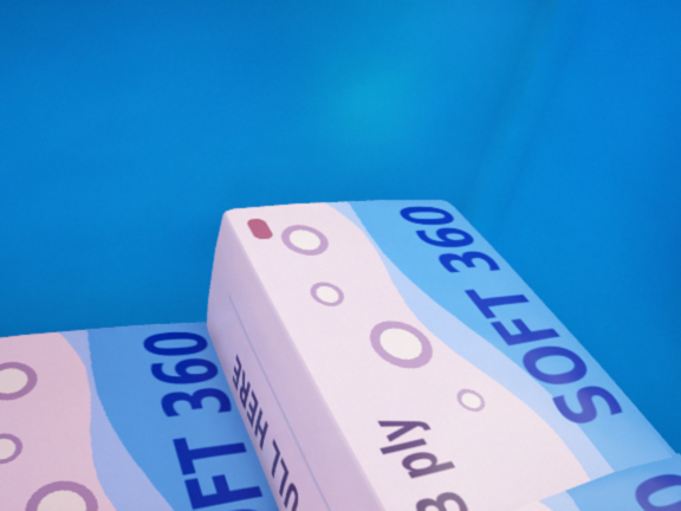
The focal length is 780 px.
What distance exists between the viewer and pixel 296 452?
8.21 inches

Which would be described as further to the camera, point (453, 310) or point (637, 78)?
point (637, 78)

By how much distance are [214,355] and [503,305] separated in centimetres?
9.8

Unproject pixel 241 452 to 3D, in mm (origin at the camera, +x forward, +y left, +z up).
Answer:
(235, 30, -59)

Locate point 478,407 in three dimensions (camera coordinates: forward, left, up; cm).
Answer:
(20.2, -3.6, -3.9)

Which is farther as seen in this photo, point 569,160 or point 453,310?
point 569,160

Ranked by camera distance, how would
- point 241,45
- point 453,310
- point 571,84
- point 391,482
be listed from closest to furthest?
1. point 391,482
2. point 453,310
3. point 241,45
4. point 571,84

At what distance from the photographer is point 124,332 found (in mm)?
263

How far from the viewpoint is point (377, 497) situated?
175 mm

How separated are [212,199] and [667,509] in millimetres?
182

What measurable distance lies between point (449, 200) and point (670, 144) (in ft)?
0.329

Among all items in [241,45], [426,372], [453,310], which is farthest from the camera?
[241,45]

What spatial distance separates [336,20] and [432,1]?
0.037 metres

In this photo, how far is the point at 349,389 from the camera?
7.78 inches

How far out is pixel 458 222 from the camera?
0.895 ft

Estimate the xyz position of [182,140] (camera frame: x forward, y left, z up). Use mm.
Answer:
(272, 55, 40)

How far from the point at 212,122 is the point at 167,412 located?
10.0cm

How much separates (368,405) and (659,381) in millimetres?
118

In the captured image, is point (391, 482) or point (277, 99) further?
point (277, 99)

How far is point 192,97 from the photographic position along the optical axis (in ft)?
0.869

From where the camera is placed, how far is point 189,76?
0.855 ft

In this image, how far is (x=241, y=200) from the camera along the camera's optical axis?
0.965 ft

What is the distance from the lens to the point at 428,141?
1.022 ft
